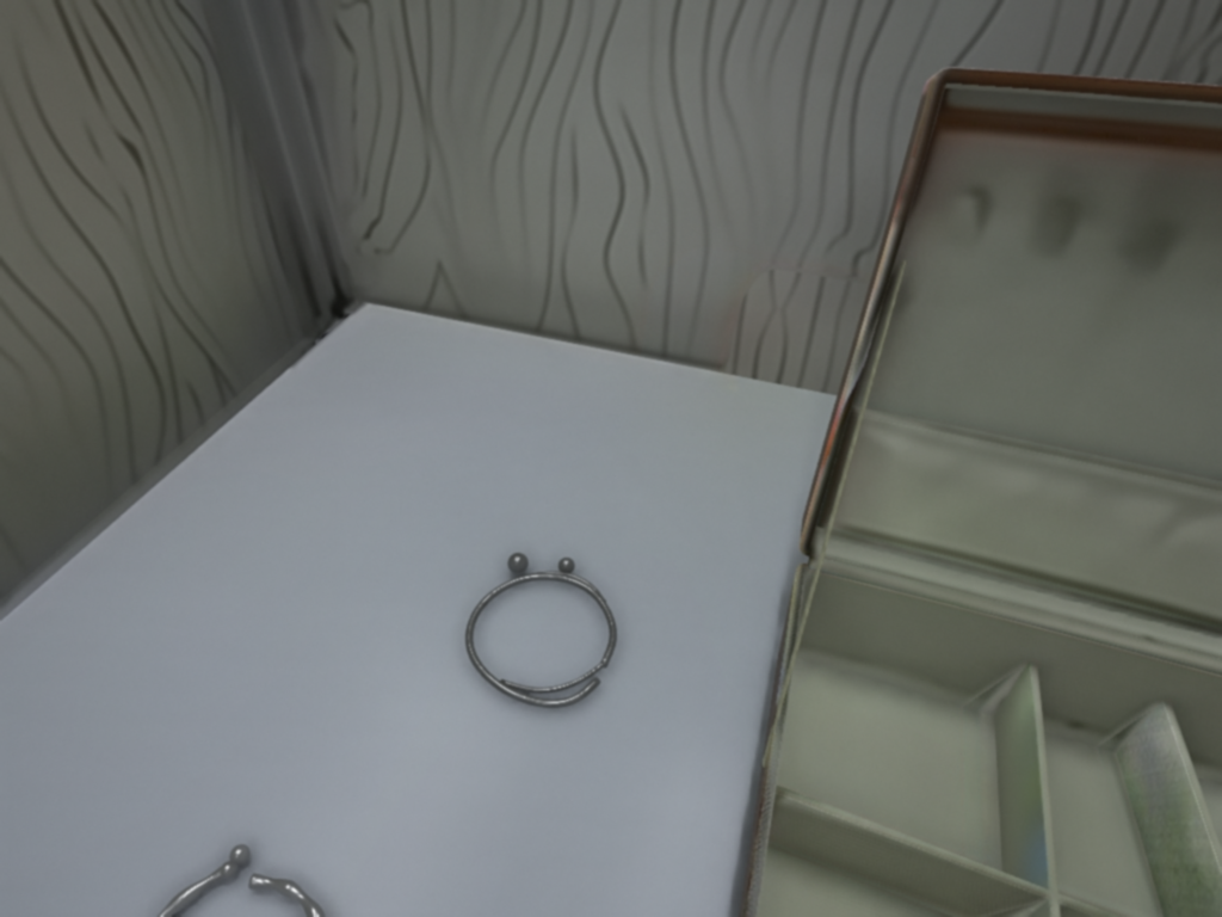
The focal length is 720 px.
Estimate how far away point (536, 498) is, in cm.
39.6
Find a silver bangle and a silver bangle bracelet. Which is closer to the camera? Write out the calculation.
Silver bangle: at (501, 685), depth: about 30.4 cm
Silver bangle bracelet: at (239, 853), depth: about 25.1 cm
Comparison: 25.1 < 30.4
Answer: silver bangle bracelet
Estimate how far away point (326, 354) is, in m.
0.502
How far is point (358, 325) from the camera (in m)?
0.532
